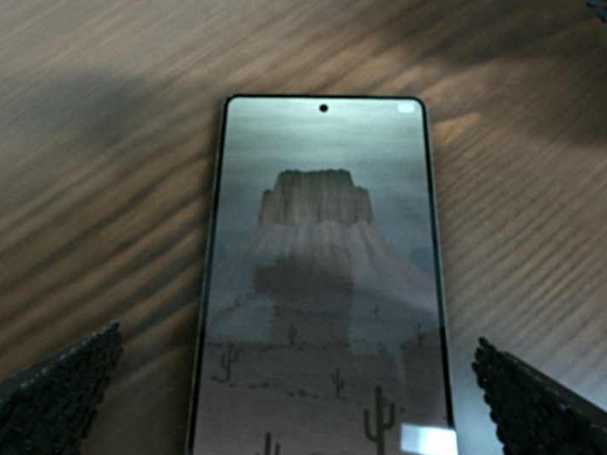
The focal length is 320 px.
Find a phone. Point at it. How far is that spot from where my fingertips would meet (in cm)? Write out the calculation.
Where the fingertips would meet: at (297, 345), depth ≈ 9.0 cm
Phone: at (326, 314), depth ≈ 10.1 cm
Ahead = object depth − fingertip depth = 10.1 − 9.0 = 1.1 cm
Right of the fingertips ≈ 0.9 cm
Down from the fingertips ≈ -0.5 cm
Distance = √(ahead² + right² + down²) = √(1.1² + 0.9² + (-0.5)²) = 1.5 cm
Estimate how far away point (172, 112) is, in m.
0.132
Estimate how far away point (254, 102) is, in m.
0.122
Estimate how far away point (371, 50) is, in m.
0.137
